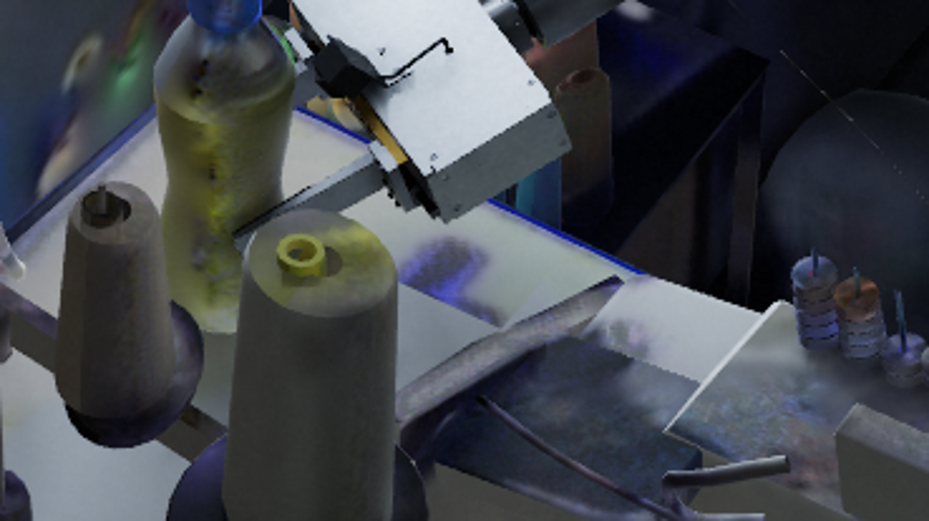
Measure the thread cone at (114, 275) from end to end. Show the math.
Actual span ≈ 12.1 cm
Edge pixels: (114, 181), (114, 417)
Apparent span = 417 - 181 = 236 px
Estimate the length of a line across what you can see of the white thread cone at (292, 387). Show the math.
Actual span ≈ 8.1 cm
Edge pixels: (232, 385), (394, 392)
Apparent span = sqrt((394 - 232)^2 + (392 - 385)^2) = 162 px
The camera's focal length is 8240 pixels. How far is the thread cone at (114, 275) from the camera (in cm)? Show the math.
Depth = focal length * actual span / apparent span = 8240 * 12.1 / 236 = 422.5 cm
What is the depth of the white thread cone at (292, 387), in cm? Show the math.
Depth = focal length * actual span / apparent span = 8240 * 8.1 / 162 = 412.0 cm
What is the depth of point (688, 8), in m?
5.063
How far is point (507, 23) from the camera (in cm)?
453.9
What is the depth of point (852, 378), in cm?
429.1
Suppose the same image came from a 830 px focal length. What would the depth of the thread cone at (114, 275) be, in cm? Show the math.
Depth = focal length * actual span / apparent span = 830 * 12.1 / 236 = 42.6 cm
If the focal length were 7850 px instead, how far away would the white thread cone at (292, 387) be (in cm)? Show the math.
Depth = focal length * actual span / apparent span = 7850 * 8.1 / 162 = 392.5 cm
